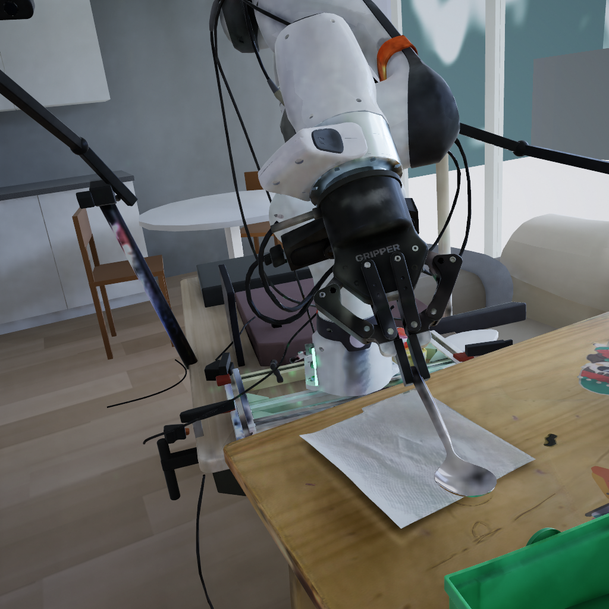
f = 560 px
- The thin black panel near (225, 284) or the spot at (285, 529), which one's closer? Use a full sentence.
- From the camera's viewpoint, the closer of the spot at (285, 529) and the thin black panel near (225, 284) is the spot at (285, 529).
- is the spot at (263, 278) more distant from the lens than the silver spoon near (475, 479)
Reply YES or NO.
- YES
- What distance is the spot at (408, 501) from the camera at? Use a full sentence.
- Measured from the camera, the spot at (408, 501) is 43.4cm away.
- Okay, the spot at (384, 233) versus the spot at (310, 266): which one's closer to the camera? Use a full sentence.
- Between the spot at (384, 233) and the spot at (310, 266), the one closer to the camera is the spot at (384, 233).
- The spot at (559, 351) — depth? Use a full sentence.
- In camera coordinates, the spot at (559, 351) has a depth of 65.4cm.
